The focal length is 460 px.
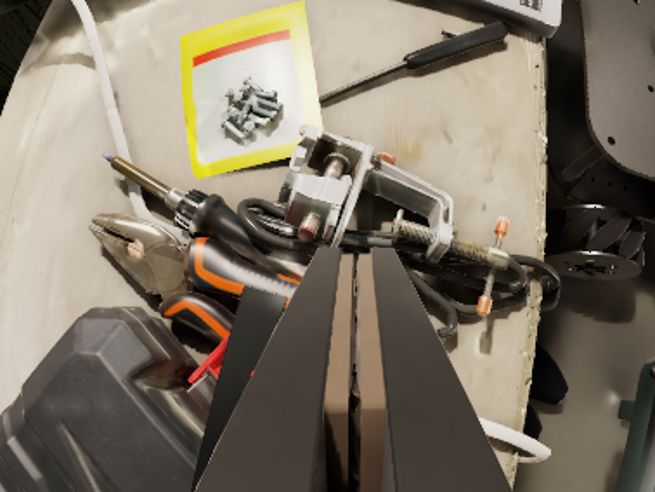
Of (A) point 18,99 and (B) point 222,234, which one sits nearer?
(B) point 222,234

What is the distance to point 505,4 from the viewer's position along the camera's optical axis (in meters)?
0.26

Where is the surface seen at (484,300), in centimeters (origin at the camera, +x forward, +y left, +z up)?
(20.7, -7.5, -2.5)

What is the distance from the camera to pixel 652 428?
1.310ft

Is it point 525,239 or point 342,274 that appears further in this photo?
point 525,239

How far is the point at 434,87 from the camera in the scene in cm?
26.0

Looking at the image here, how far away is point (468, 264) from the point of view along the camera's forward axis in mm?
230

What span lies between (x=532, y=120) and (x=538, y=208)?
58mm

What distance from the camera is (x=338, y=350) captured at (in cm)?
4.4

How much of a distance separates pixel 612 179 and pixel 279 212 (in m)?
0.64

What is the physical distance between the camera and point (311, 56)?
26.1 centimetres

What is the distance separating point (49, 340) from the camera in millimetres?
235

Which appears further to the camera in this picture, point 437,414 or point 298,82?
point 298,82

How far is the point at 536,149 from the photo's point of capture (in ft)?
0.82

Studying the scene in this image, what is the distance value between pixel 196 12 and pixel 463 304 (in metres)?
0.26

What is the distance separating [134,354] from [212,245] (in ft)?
0.24

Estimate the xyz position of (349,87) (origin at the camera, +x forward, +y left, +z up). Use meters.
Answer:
(0.255, -0.011, 0.092)
